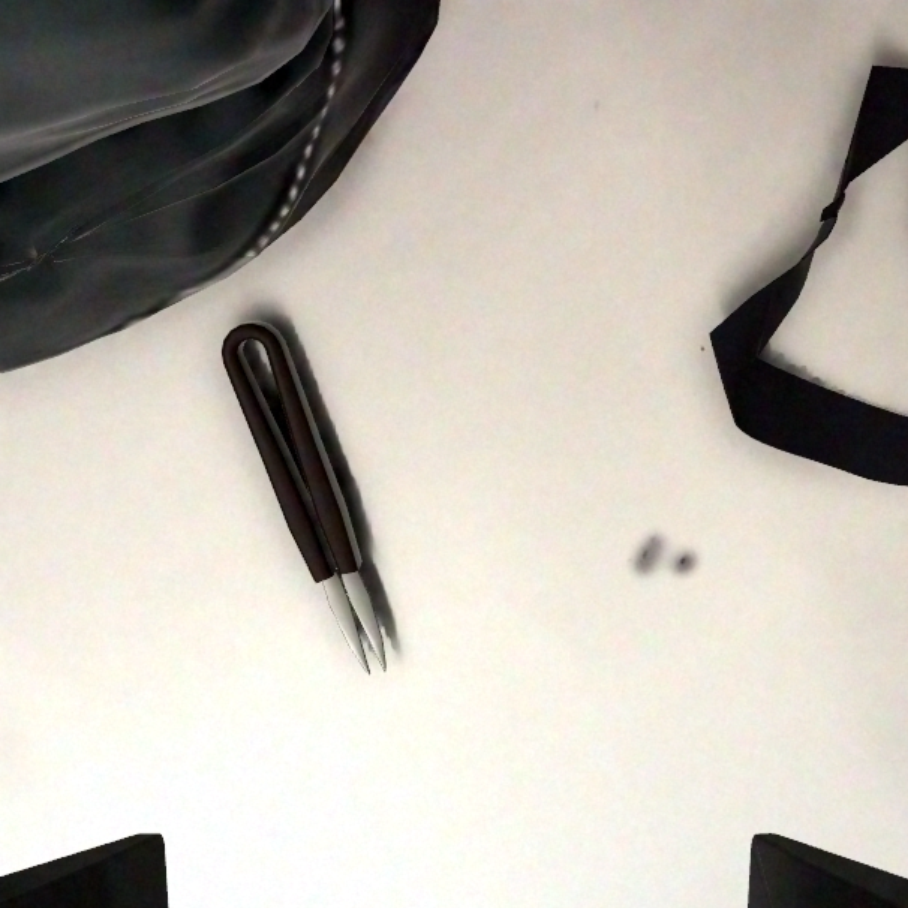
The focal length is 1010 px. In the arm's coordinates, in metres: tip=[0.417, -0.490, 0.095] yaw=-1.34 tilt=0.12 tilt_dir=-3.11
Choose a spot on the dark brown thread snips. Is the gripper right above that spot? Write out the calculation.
Dark brown thread snips: pixel (322, 558)
Spot straight below the gripper: (486, 463)
Gap right in the image ≈ -0.045 m
Gap up in the image ≈ -0.025 m
Image right, in the arm's axes = (cos(yaw), sin(yaw)) = (cos(-1.34), sin(-1.34)) = (0.229, -0.973)
Image up, in the arm's axes = (-sin(yaw), cos(yaw)) = (0.973, 0.229)
Move = gap right * image right + gap up * image up = -0.045 * (0.229, -0.973) + (-0.025) * (0.973, 0.229) = (-0.035, 0.038) m
Goal = tip + move = (0.417, -0.490) + (-0.035, 0.038) = (0.382, -0.452) m
Length of the move = sqrt((-0.035)^2 + 0.038^2) = 0.052 m
Lined up (within 0.02 m)? 0.052 >= 0.02, so no
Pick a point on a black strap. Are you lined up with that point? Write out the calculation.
Black strap: pixel (766, 406)
Spot straight below the gripper: (486, 463)
Gap right in the image ≈ 0.073 m
Gap up in the image ≈ 0.019 m
Image right, in the arm's axes = (cos(yaw), sin(yaw)) = (cos(-1.34), sin(-1.34)) = (0.229, -0.973)
Image up, in the arm's axes = (-sin(yaw), cos(yaw)) = (0.973, 0.229)
Move = gap right * image right + gap up * image up = 0.073 * (0.229, -0.973) + 0.019 * (0.973, 0.229) = (0.035, -0.067) m
Goal = tip + move = (0.417, -0.490) + (0.035, -0.067) = (0.452, -0.557) m
Length of the move = sqrt(0.035^2 + (-0.067)^2) = 0.076 m
Lined up (within 0.02 m)? 0.076 >= 0.02, so no
